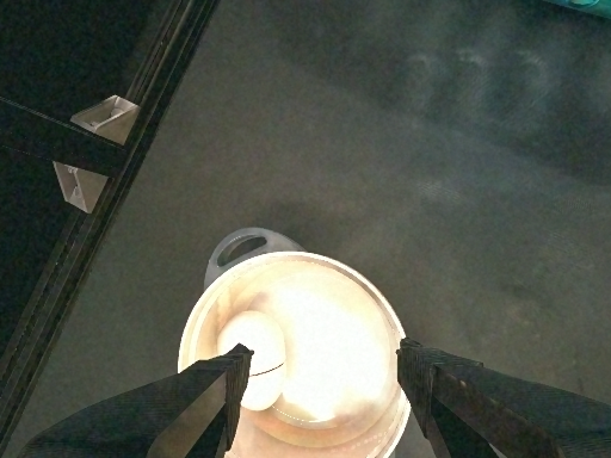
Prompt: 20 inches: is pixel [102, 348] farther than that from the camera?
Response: No.

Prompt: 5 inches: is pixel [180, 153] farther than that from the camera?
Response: Yes.

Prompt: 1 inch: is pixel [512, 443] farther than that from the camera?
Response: Yes.

